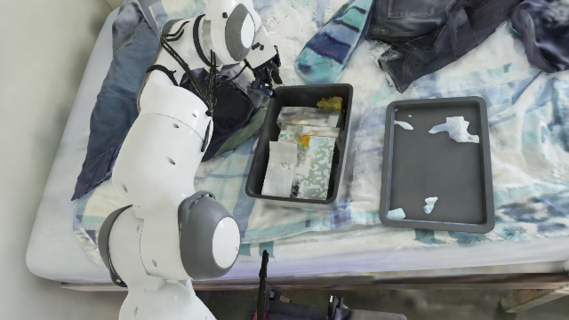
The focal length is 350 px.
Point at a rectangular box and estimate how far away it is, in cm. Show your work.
Pixel: (284, 116)
Edge pixels: (278, 117), (343, 121)
Size in pixels = √((343 − 278)² + (121 − 117)²) = 65 px
True size ≈ 19.0 cm
Depth = focal length × true size ÷ size in pixels = 350 × 19.0 ÷ 65 = 102.3 cm
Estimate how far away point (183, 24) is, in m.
0.653
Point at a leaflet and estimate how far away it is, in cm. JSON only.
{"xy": [297, 134], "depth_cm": 97.8}
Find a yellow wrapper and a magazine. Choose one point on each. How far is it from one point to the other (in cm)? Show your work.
Yellow wrapper: pixel (336, 107), depth ≈ 98.9 cm
Magazine: pixel (316, 156), depth ≈ 94.2 cm
Gap in the image plane ≈ 15.5 cm
Depth gap = 98.9 − 94.2 = 4.7 cm
Straight-line distance = √(gap in the image plane² + depth gap²) = √(15.5² + 4.7²) = 16.2 cm
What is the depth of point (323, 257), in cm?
90.5
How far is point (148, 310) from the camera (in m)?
0.443
